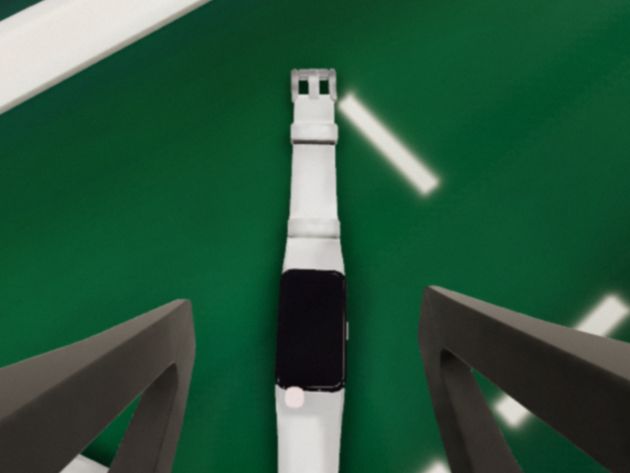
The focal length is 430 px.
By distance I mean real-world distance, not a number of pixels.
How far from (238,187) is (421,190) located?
7.7cm

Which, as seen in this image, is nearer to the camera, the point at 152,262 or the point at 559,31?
the point at 152,262

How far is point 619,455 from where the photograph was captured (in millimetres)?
42

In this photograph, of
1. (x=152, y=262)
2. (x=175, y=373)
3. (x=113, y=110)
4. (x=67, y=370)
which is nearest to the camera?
(x=67, y=370)

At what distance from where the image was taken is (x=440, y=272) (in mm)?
171

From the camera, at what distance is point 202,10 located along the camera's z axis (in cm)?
21.5

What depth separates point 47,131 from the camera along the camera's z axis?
7.34 inches

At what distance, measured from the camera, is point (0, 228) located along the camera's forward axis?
170 mm

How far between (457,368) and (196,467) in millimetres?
102

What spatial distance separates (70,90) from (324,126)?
12.0 centimetres

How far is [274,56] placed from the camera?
20.6 centimetres

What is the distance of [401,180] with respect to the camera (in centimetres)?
18.5

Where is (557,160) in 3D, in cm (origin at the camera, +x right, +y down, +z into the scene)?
(10.4, -3.3, 19.1)

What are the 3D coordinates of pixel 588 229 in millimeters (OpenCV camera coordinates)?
(111, -3, 180)

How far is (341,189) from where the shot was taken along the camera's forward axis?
182 mm

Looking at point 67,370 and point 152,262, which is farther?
point 152,262

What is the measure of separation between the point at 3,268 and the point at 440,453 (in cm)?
17.5

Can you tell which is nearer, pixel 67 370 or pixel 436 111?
pixel 67 370

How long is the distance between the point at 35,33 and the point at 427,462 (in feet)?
0.822

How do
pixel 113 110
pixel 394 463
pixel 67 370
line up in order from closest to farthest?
pixel 67 370
pixel 394 463
pixel 113 110

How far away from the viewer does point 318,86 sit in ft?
0.638

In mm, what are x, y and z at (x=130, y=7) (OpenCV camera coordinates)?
(-92, -114, 209)

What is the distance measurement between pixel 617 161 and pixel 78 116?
0.783ft
